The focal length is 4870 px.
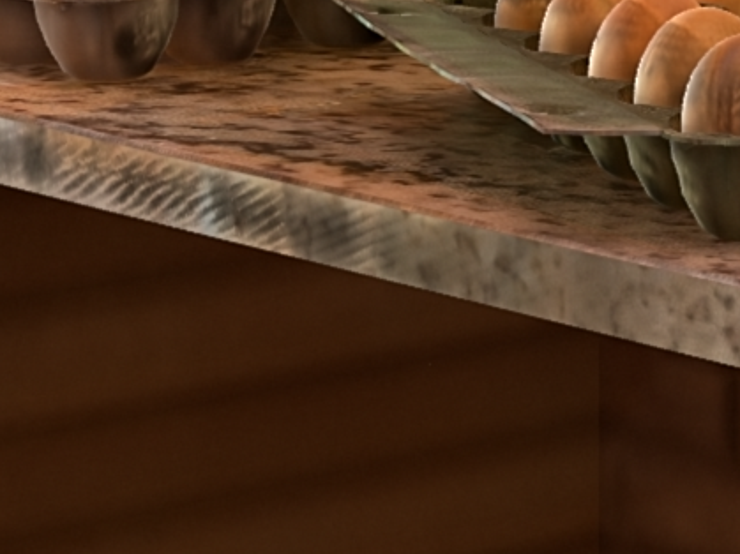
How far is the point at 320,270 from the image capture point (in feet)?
7.160

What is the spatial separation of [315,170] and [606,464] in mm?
770

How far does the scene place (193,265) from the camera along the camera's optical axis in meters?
2.136

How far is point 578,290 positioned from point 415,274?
7.6 cm

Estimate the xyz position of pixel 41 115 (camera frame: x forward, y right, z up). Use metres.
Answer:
(1.658, -0.112, 0.055)

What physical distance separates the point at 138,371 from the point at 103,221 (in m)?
0.071

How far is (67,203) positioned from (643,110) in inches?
25.98

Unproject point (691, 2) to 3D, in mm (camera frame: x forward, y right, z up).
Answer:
(1526, 101, 86)

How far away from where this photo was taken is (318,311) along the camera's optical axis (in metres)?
2.185

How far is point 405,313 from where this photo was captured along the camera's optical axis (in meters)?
2.218

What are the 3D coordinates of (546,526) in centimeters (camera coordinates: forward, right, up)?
(229.4, 8.3, -11.8)

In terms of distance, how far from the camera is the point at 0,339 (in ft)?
6.812

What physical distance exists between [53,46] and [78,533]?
0.440 meters

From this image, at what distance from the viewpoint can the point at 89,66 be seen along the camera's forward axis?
1.719m

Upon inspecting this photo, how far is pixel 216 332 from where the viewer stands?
7.054ft

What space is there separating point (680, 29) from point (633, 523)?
0.842 meters

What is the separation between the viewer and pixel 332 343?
7.197 feet

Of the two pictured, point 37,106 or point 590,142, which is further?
point 37,106

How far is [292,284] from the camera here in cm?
217.3
